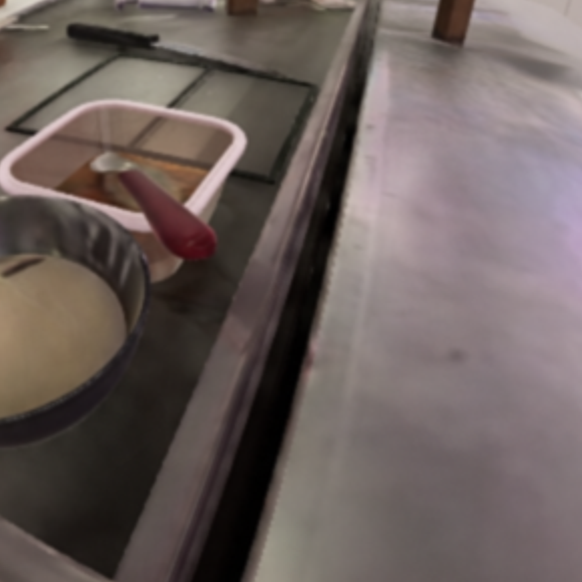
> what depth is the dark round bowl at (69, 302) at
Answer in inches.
about 7.8 inches
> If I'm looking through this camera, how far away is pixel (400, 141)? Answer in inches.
about 12.1 inches
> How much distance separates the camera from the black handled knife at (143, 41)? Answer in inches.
about 19.3 inches
